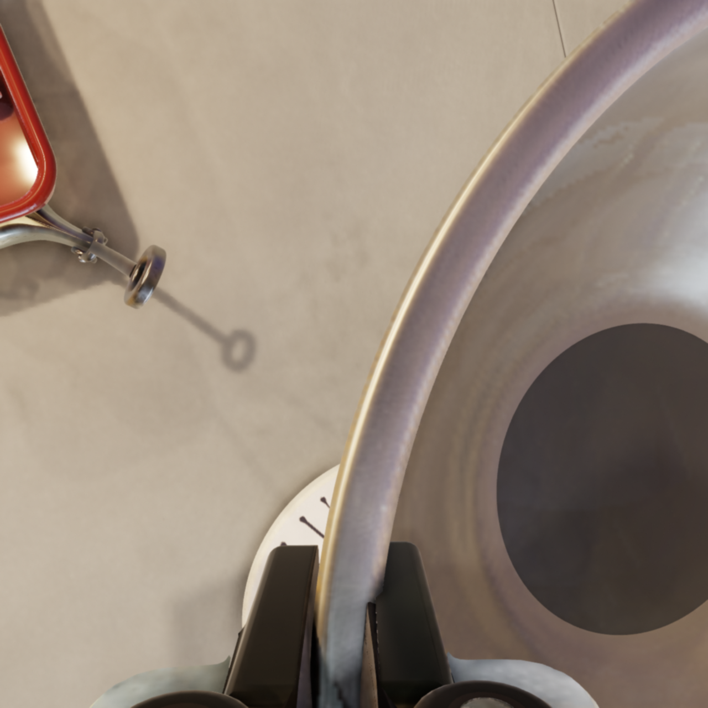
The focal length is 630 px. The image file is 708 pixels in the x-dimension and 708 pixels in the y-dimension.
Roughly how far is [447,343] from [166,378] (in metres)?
0.13

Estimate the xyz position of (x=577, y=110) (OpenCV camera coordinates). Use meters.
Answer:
(0.025, -0.027, 0.069)

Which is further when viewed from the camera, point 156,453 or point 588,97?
point 156,453

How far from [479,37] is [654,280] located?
0.319 feet

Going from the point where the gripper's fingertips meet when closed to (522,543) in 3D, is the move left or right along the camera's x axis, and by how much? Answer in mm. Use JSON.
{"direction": "right", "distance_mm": 43}

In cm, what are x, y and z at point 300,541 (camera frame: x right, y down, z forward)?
(-1.6, 5.5, 18.6)

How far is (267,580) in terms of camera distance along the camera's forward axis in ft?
0.24

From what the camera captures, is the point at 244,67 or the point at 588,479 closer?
the point at 588,479

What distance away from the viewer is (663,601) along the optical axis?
0.17m

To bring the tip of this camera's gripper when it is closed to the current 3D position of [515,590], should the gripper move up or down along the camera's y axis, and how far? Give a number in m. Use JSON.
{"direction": "down", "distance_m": 0.021}

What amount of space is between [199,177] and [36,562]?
11.9cm

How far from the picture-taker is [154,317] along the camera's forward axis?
0.18 metres

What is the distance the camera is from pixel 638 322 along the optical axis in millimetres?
159

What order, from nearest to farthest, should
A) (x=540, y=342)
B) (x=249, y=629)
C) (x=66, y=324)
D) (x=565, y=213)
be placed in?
(x=249, y=629) < (x=565, y=213) < (x=540, y=342) < (x=66, y=324)

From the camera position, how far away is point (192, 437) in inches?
7.29

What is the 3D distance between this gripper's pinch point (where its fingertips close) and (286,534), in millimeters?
100

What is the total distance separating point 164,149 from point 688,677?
199mm

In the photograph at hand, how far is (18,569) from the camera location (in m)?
0.18

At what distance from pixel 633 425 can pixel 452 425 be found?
0.06 metres

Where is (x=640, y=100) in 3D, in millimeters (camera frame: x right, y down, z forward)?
(48, -42, 105)

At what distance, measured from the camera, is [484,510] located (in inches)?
5.93

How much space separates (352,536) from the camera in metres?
0.07

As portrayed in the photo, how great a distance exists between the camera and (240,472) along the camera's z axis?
0.19 m

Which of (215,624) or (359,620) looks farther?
(215,624)

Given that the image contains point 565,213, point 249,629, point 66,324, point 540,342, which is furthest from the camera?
point 66,324

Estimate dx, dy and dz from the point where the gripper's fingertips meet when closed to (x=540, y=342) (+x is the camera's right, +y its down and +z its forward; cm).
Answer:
(4.6, -3.9, 6.3)

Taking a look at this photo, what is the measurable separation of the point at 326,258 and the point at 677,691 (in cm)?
14.8
